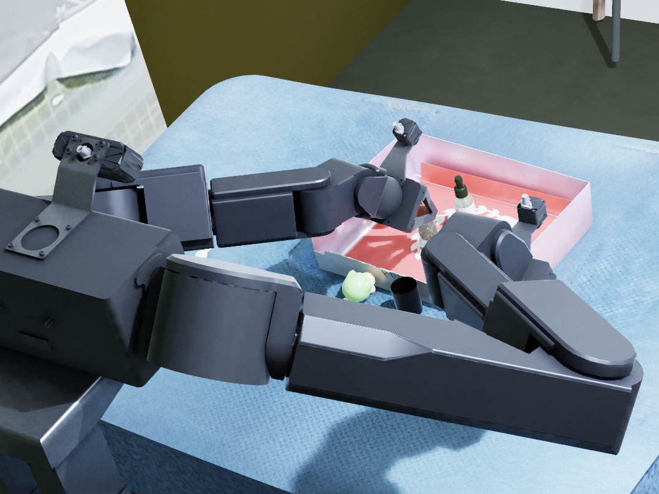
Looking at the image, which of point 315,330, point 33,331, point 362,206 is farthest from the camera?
point 362,206

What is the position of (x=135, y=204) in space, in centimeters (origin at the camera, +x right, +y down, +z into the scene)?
(-23.8, -5.2, 238.5)

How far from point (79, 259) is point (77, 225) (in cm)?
5.4

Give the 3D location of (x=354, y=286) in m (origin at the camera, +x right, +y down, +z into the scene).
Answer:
(0.033, 0.053, 2.560)

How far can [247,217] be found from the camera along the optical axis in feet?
7.86

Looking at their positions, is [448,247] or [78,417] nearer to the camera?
[78,417]

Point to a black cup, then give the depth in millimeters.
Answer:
[408, 289], 2544 millimeters

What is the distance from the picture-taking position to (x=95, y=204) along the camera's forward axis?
2.37 meters

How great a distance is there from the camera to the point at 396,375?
183.9 cm

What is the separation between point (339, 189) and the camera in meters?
2.41

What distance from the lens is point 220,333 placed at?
181.2 cm

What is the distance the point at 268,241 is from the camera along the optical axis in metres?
2.42

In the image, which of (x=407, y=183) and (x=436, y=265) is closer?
(x=436, y=265)

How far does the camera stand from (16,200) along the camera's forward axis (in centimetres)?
200.4

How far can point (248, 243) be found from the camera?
242.0 cm

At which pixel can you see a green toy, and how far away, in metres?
(359, 292), 2.560 metres

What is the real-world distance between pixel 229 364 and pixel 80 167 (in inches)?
11.31

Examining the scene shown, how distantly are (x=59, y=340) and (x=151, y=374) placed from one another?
0.332 feet

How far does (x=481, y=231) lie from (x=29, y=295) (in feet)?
1.64
